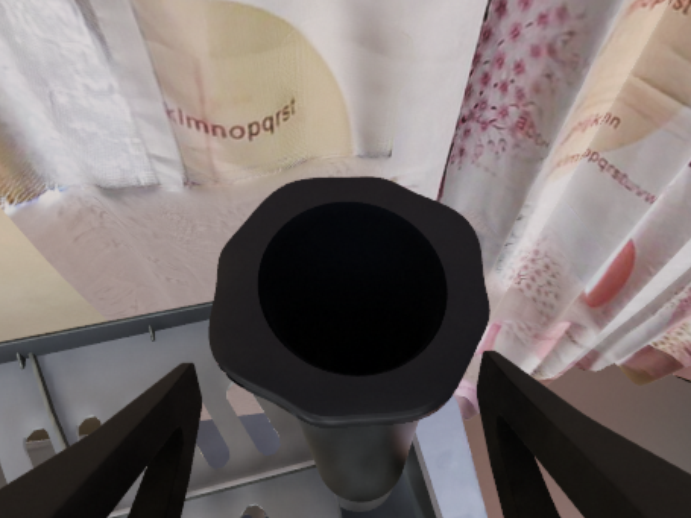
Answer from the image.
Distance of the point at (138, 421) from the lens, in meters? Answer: 0.086
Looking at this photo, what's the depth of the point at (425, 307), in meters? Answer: 0.097
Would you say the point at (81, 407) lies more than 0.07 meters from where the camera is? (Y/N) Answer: Y
